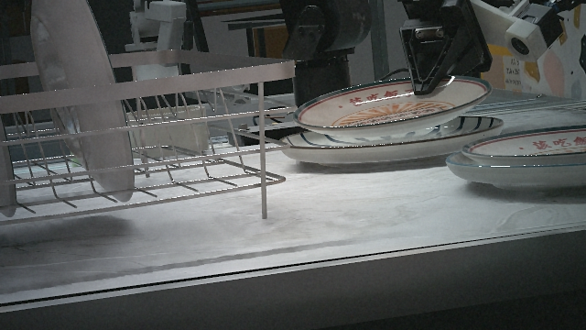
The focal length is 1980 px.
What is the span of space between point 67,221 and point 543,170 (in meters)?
0.382

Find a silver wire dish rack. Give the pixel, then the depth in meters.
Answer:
(213,80), 1.416 meters

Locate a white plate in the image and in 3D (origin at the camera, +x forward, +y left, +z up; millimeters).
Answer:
(350, 119), at (1798, -52, 41)

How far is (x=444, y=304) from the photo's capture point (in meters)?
1.282

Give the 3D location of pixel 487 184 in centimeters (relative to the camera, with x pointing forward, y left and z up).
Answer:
(152.5, -15.0, -1.5)

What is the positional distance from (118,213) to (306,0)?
51.4 cm

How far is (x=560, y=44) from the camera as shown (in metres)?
2.263

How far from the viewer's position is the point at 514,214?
1.375 metres

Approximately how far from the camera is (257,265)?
1274mm

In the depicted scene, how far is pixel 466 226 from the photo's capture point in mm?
1346

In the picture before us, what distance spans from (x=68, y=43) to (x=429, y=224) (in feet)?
0.993

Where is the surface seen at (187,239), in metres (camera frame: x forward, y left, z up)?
(1.392, 0.074, -0.052)

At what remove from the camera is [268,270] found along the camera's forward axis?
4.141 feet

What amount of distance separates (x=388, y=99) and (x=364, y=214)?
428 millimetres

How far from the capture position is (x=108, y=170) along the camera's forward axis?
4.618 feet

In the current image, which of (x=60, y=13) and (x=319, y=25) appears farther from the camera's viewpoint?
(x=319, y=25)

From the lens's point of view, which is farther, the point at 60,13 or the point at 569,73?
the point at 569,73

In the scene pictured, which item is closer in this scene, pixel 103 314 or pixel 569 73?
pixel 103 314

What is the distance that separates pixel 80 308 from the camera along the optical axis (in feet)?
3.994
